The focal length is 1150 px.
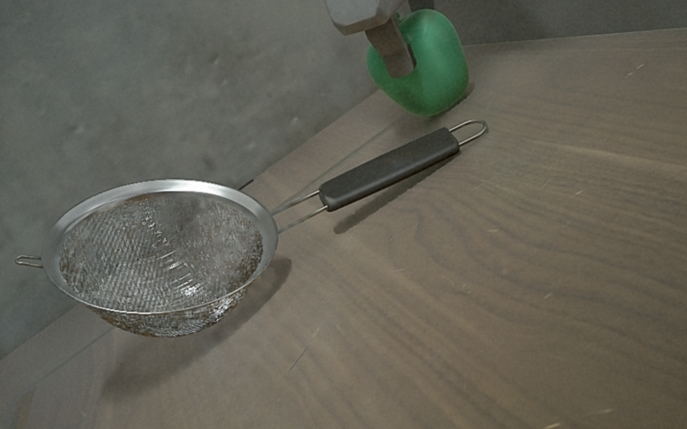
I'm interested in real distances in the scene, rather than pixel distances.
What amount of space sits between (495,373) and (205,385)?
0.242 meters

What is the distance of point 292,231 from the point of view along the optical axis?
0.803 metres

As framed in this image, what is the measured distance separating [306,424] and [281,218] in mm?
420

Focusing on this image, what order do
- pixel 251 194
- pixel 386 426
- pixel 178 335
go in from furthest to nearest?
pixel 251 194 → pixel 178 335 → pixel 386 426

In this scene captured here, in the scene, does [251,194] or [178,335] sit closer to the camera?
[178,335]

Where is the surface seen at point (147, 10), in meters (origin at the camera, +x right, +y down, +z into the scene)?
(-0.189, -0.198, 1.105)

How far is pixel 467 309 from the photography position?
46.1 cm

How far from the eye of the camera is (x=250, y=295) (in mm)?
713

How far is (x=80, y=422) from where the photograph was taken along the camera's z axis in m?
0.692

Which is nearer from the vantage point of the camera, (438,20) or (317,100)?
(438,20)

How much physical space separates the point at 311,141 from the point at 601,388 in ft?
2.617

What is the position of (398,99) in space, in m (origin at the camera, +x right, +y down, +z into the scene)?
(0.040, -0.085, 0.841)

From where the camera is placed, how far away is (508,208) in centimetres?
54.6

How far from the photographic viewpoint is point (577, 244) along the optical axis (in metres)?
0.451

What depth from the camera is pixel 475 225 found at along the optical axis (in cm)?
55.5

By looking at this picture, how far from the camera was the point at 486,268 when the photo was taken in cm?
49.1

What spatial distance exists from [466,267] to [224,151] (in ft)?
2.141
